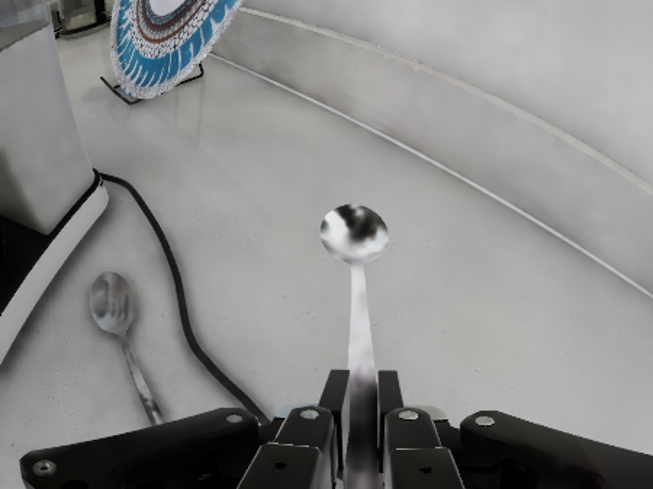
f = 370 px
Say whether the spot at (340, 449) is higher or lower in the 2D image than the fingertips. The spot at (340, 449) is lower in the 2D image.
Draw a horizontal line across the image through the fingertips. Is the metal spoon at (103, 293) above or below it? In the image, the metal spoon at (103, 293) is above the fingertips.
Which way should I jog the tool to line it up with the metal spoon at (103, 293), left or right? Left!
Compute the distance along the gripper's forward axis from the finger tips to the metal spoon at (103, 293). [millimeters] About 108 mm, forward only.
